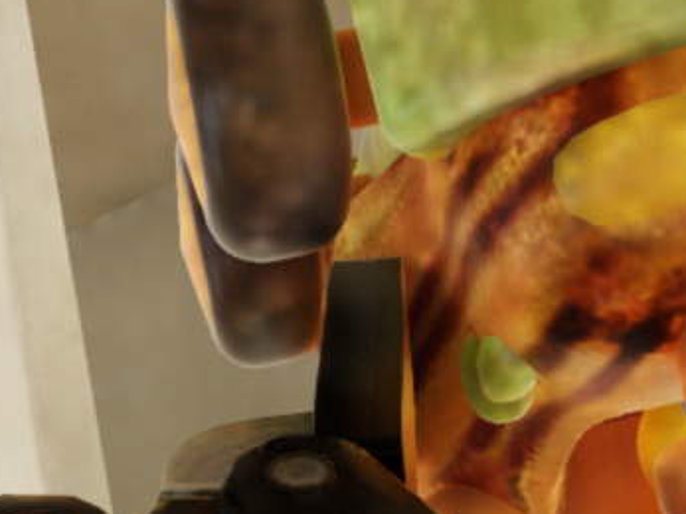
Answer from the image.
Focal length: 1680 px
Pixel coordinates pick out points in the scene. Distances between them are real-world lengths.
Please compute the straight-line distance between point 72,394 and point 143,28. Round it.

Approx. 36 centimetres.

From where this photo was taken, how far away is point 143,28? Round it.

Approx. 79 centimetres.

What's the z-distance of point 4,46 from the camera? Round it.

Approx. 49 centimetres.

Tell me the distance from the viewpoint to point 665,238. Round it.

Approx. 12 centimetres.

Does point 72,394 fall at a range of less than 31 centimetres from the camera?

No.

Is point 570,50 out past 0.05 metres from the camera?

Yes.

